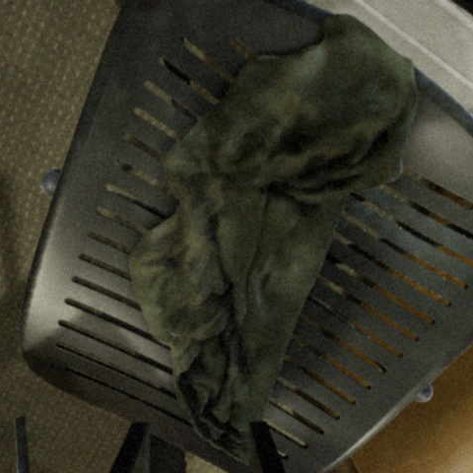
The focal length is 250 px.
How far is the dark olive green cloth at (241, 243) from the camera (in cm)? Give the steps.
Physical size ≈ 38.1 cm
Edges: (173, 375), (358, 19)
Size in pixels = √((358 - 173)² + (375 - 19)²) = 401 px
Depth = focal length × physical size / size in pixels = 250 × 38.1 / 401 = 23.8 cm
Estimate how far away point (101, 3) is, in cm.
62.7
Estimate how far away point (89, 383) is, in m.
0.296
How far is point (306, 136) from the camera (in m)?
0.234
